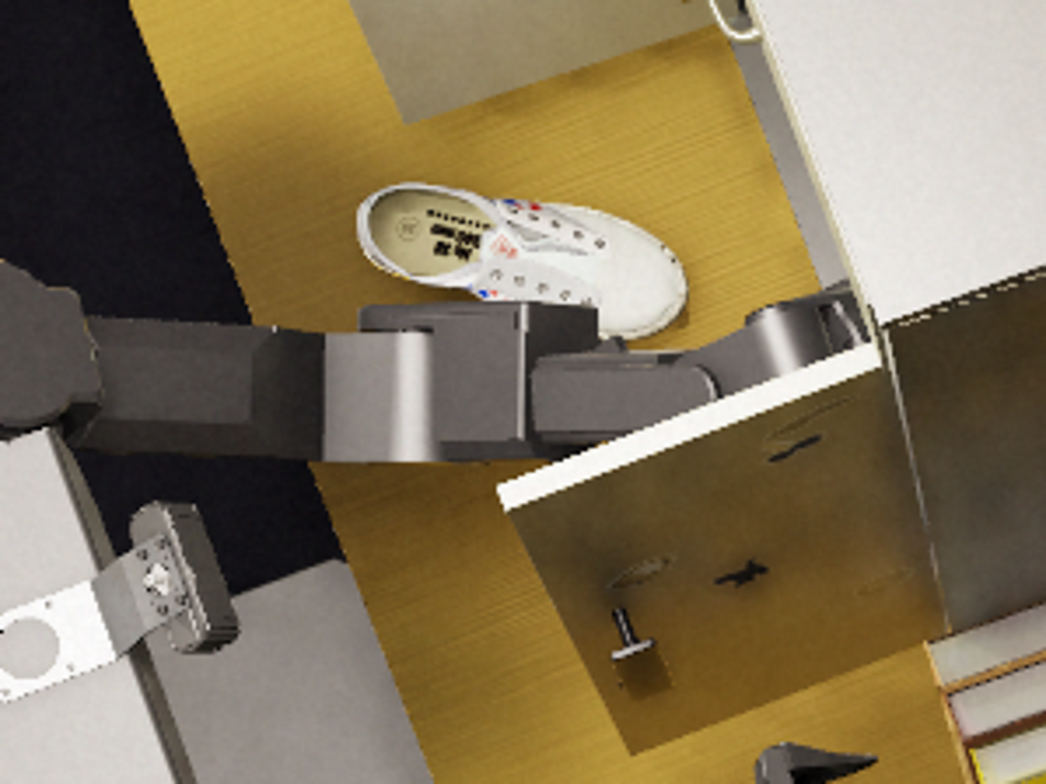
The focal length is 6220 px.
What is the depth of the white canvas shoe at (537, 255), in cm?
454.7
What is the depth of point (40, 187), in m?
5.336
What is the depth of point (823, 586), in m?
4.065
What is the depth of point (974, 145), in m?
3.441
